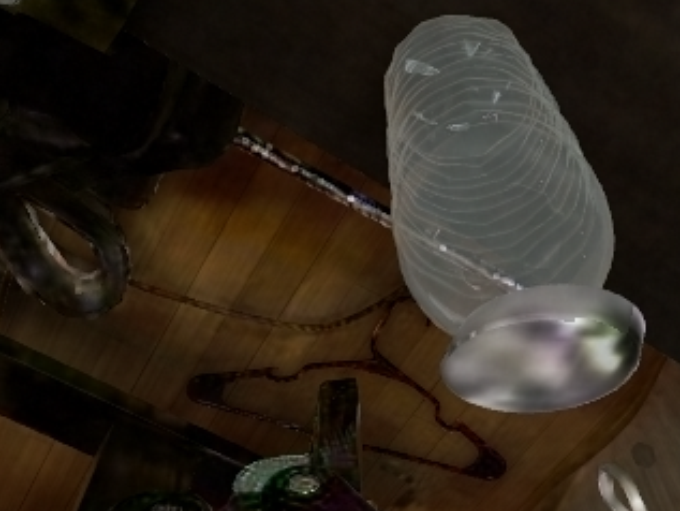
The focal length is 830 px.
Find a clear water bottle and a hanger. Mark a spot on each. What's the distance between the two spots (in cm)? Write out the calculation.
Clear water bottle: at (513, 170), depth ≈ 20.3 cm
Hanger: at (204, 383), depth ≈ 99.2 cm
Offset in the image plane ≈ 29.2 cm
Depth offset = 99.2 - 20.3 = 78.9 cm
Total distance = sqrt(offset in the image plane^2 + depth offset^2) = sqrt(29.2^2 + 78.9^2) = 84.1 cm
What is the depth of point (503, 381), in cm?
18.2
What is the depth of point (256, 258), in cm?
91.3
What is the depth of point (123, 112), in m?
0.674
